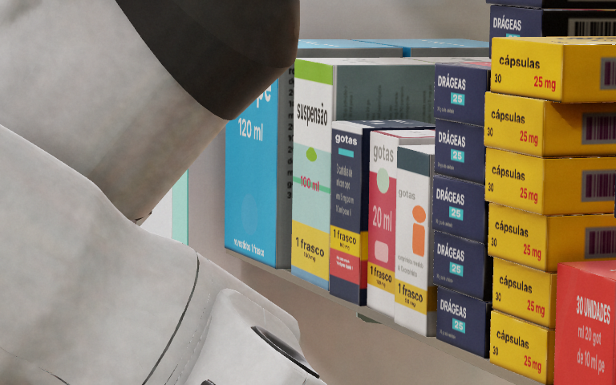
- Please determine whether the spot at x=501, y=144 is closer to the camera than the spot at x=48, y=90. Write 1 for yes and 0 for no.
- 0
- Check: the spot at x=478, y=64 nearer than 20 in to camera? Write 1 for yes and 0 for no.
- 0
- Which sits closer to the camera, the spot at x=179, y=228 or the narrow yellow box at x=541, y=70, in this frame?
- Depth-wise, of the spot at x=179, y=228 and the narrow yellow box at x=541, y=70, the nearer is the narrow yellow box at x=541, y=70.
